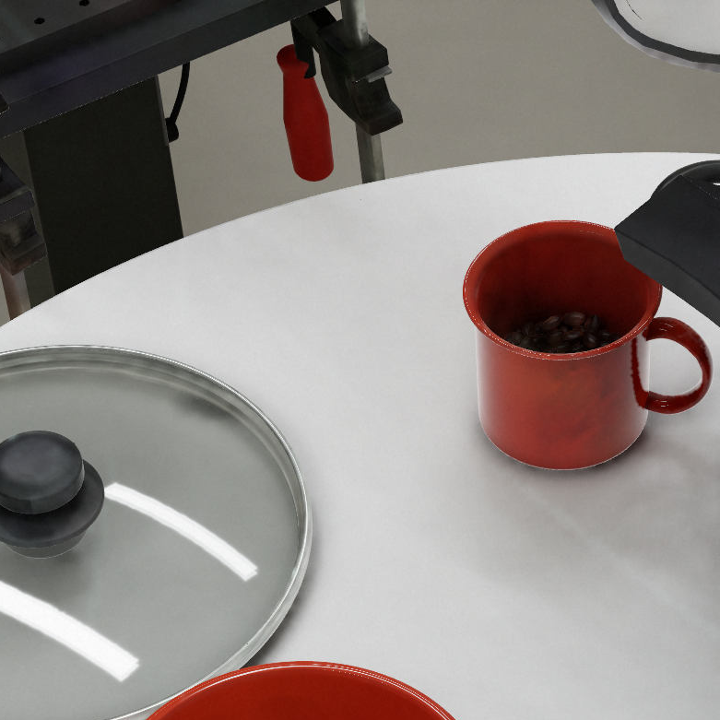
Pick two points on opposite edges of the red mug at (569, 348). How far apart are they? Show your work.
Physical size ≈ 11.4 cm
Edges: (499, 237), (631, 444)
Size in pixels = √((631 − 499)² + (444 − 237)²) = 246 px
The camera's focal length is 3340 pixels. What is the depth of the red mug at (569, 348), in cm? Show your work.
Distance = focal length × physical size ÷ size in pixels = 3340 × 11.4 ÷ 246 = 154.8 cm
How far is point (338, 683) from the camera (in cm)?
140.8
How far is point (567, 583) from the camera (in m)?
1.505
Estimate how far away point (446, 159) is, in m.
2.861
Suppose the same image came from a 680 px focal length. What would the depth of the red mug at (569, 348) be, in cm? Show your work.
Distance = focal length × physical size ÷ size in pixels = 680 × 11.4 ÷ 246 = 31.5 cm
